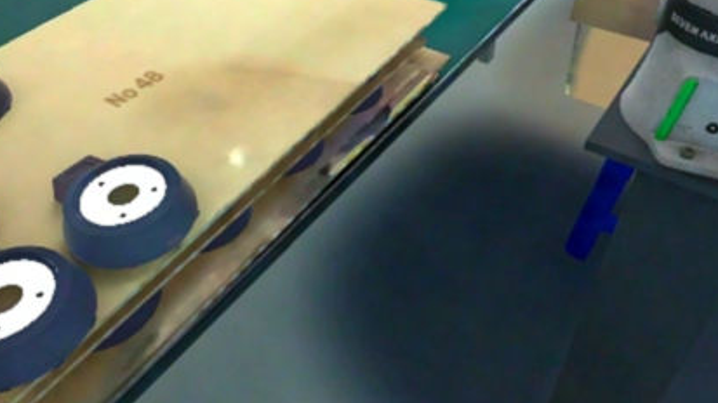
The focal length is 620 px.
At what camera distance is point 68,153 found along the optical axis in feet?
1.675

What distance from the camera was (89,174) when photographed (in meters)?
0.449

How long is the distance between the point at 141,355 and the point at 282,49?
315 millimetres

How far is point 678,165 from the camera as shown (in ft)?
1.922

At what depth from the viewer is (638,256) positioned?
74.6 centimetres

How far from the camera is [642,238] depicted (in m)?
0.726

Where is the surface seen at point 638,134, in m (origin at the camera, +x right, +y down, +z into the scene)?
(0.286, -0.069, 0.623)

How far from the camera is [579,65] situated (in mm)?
1125

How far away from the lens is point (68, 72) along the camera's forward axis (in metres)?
0.592

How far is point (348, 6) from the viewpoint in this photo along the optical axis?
66.1 centimetres

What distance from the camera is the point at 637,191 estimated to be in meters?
0.688

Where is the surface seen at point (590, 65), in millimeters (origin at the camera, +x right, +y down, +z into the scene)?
(424, -251, 1112)

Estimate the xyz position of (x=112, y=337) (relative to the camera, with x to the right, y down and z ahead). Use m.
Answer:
(-0.176, 0.096, 0.448)
